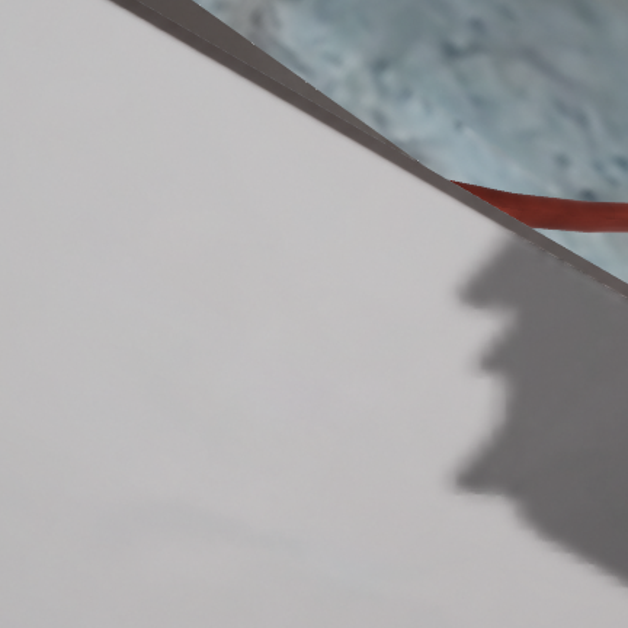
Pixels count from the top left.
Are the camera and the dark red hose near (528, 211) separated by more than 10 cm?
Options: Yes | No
Yes
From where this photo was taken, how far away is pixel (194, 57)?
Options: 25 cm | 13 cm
13 cm
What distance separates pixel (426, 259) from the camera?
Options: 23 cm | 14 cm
14 cm
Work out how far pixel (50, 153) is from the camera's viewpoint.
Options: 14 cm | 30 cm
14 cm
